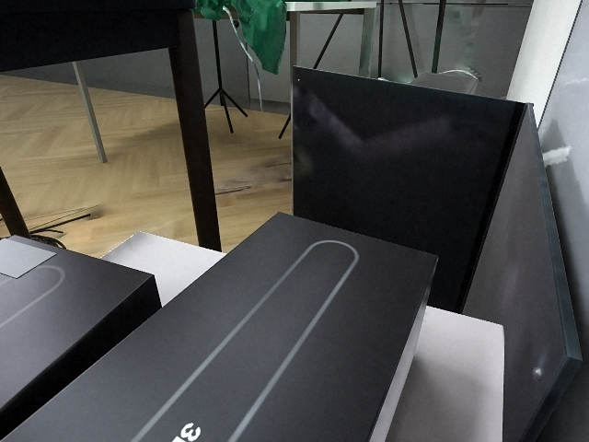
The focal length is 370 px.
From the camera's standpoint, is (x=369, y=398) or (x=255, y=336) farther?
(x=255, y=336)

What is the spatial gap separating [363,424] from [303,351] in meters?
0.034

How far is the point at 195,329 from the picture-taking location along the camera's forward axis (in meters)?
0.153

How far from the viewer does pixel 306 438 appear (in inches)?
4.53

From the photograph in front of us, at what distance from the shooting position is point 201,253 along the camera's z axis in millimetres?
329

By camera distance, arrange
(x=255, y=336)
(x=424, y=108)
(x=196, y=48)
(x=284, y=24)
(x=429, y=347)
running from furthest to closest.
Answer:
(x=284, y=24) > (x=424, y=108) > (x=196, y=48) > (x=429, y=347) > (x=255, y=336)

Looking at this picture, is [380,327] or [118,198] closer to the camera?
[380,327]

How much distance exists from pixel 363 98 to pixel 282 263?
0.540 meters

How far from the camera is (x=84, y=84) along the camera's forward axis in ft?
5.758

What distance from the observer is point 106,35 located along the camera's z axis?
1.291ft

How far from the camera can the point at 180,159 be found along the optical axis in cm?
199.4

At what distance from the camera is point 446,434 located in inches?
7.58

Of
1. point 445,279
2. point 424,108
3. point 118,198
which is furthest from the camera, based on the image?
point 118,198

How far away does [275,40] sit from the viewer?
111.1 cm

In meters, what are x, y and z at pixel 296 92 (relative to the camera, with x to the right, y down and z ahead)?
(0.005, -0.268, 0.777)

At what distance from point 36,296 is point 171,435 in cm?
10.1

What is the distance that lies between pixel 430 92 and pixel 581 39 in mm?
184

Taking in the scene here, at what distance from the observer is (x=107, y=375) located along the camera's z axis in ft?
0.441

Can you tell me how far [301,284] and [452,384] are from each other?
4.63 inches

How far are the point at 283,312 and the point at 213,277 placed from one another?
0.042 metres

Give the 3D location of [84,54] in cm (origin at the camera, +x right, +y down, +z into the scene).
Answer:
(-21.3, -16.8, 37.6)

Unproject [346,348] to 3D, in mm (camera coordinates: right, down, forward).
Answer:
(20, 50, 145)

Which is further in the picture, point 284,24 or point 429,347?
point 284,24
